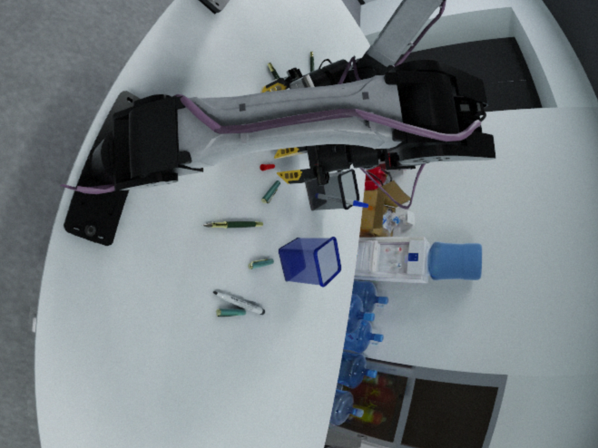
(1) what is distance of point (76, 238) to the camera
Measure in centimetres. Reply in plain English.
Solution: Point (76, 238) is at a depth of 27.7 cm.
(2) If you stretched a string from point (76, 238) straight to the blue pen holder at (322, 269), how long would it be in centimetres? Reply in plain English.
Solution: The Euclidean distance from point (76, 238) to the blue pen holder at (322, 269) measures 49.1 cm.
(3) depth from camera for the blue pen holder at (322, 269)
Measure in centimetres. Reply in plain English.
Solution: From the viewpoint of this photo, the blue pen holder at (322, 269) is 62.9 cm away.
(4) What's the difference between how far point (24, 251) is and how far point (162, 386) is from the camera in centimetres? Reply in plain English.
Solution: In this image, point (24, 251) is behind point (162, 386) by roughly 42.1 cm.
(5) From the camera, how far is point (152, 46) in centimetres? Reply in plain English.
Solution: Point (152, 46) is at a depth of 34.5 cm.
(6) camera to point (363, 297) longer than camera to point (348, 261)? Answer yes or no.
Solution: Yes
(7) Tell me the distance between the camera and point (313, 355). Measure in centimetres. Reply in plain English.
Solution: By my estimate, point (313, 355) is 68.7 cm from the camera.
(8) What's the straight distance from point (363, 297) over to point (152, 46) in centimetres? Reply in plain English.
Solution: Point (363, 297) and point (152, 46) are 229.6 cm apart.
